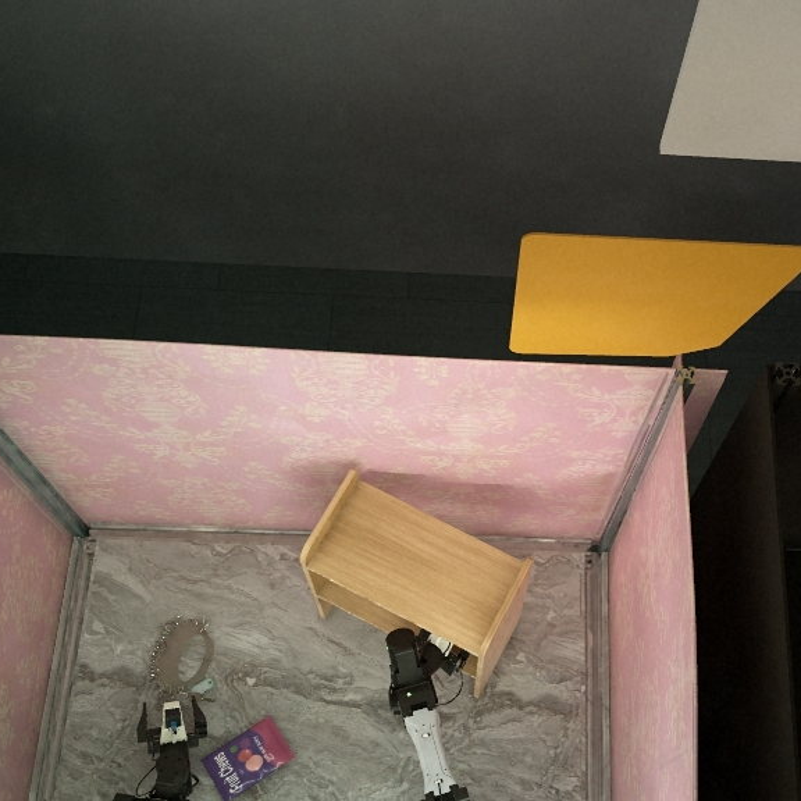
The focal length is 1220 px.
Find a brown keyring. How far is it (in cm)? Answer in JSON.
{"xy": [175, 648], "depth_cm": 266.4}
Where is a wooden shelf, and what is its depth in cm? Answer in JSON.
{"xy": [462, 604], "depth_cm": 233.4}
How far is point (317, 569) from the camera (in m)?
2.338
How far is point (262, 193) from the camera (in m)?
3.550
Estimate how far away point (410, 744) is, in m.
2.629
